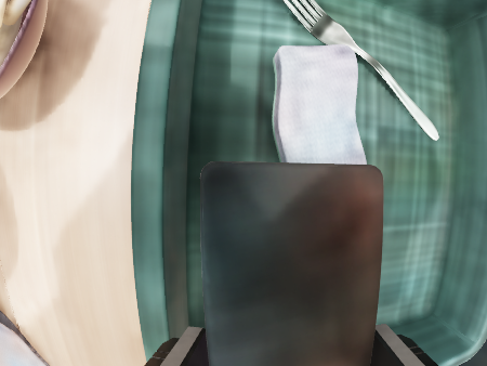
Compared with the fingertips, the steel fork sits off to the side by 1.4 in to the right.
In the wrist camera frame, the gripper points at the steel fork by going up.
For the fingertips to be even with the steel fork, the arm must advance 3.9 in.
